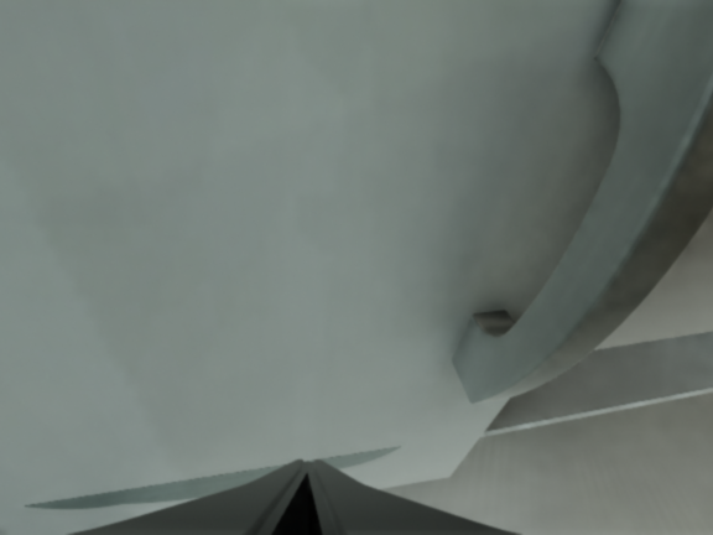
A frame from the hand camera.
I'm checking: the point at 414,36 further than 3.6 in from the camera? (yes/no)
No

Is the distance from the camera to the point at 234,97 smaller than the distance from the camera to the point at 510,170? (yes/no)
Yes

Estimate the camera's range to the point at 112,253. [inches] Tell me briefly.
About 3.4 in from the camera.

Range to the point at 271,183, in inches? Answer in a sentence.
I'd estimate 3.3 in.

